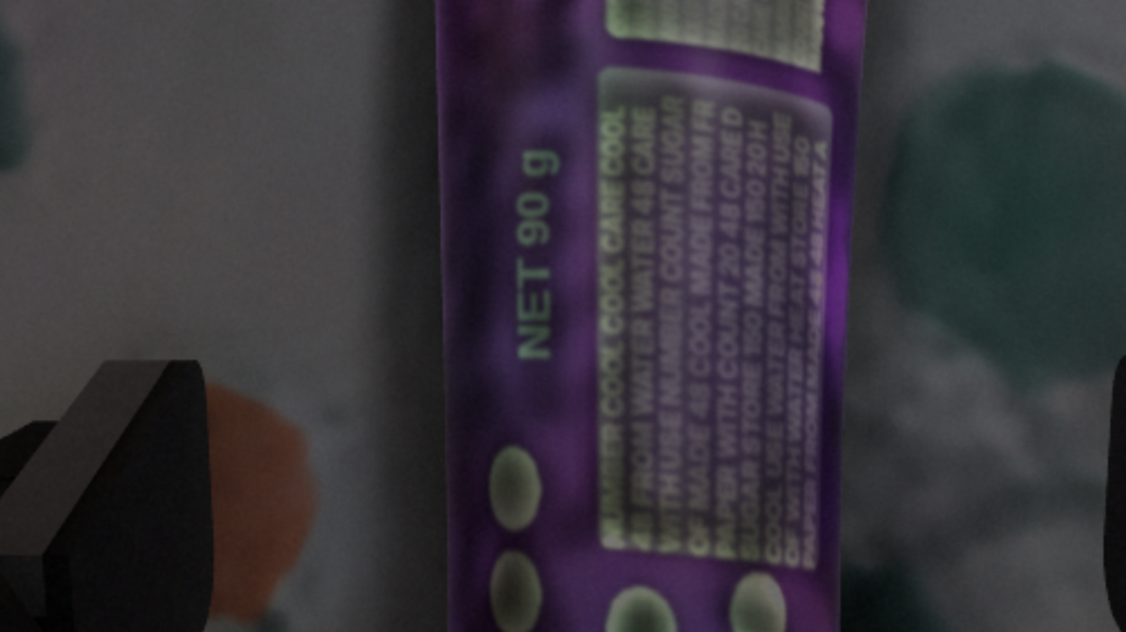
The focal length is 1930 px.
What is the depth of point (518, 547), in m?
0.151
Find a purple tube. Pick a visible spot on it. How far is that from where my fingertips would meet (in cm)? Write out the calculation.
Where the fingertips would meet: pixel (660, 466), depth ≈ 15.5 cm
Purple tube: pixel (679, 529), depth ≈ 14.8 cm
Forward = object depth − fingertip depth = 14.8 − 15.5 = -0.7 cm
Right of the fingertips ≈ 0.1 cm
Down from the fingertips ≈ 0.4 cm
Straight-line distance = √(forward² + right² + down²) = √((-0.7)² + 0.1² + 0.4²) = 0.8 cm
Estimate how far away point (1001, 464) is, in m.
0.181
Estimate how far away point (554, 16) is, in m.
0.161
